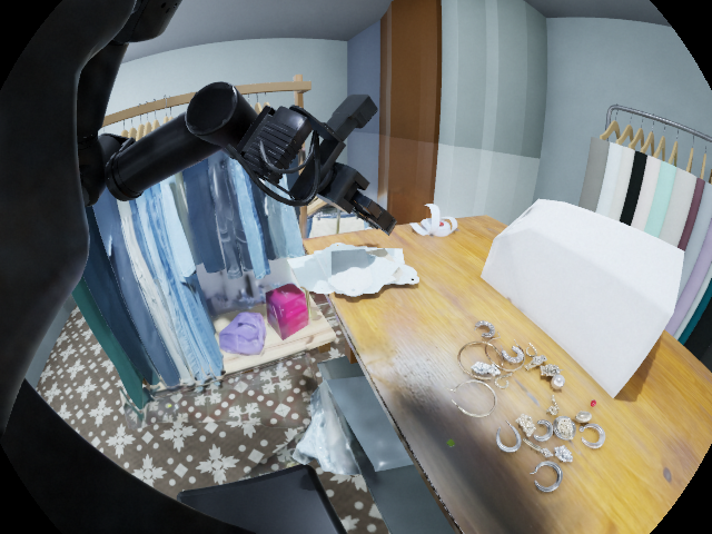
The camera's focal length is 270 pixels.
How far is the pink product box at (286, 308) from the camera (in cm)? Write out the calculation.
Actual size ≈ 27.7 cm
Edge pixels: (278, 287), (296, 332)
Apparent size = √((296 - 278)² + (332 - 287)²) = 48 px
Depth = focal length × actual size / apparent size = 270 × 27.7 / 48 = 155.8 cm
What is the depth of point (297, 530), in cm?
56.9
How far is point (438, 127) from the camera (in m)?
1.868
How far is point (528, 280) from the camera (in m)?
0.334
